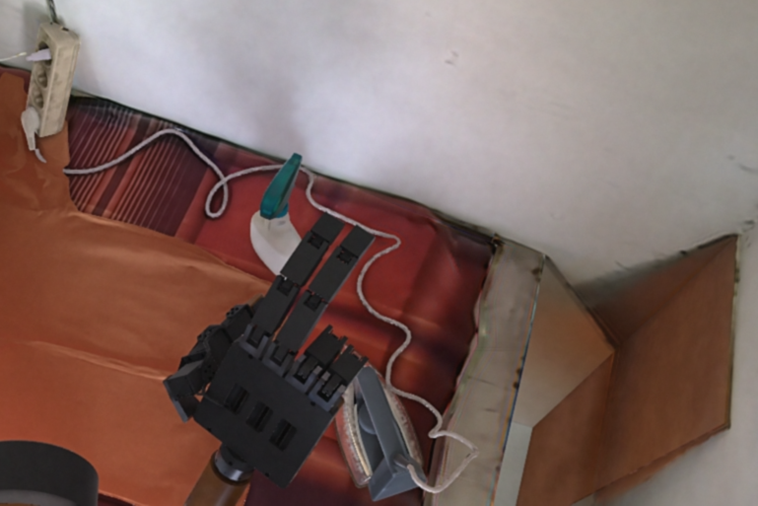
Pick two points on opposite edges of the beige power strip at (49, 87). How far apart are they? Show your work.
True size ≈ 6.7 cm
Endpoints: (29, 83), (70, 91)
Apparent size = √((70 - 29)² + (91 - 83)²) = 42 px
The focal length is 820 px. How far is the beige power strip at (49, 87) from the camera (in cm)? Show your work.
Distance from the camera = focal length × true size / apparent size = 820 × 6.7 / 42 = 130.8 cm
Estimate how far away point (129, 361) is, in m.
1.192
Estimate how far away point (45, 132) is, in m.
1.346
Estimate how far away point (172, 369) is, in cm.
118.8
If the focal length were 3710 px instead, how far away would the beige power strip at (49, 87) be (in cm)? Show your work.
Distance from the camera = focal length × true size / apparent size = 3710 × 6.7 / 42 = 591.8 cm
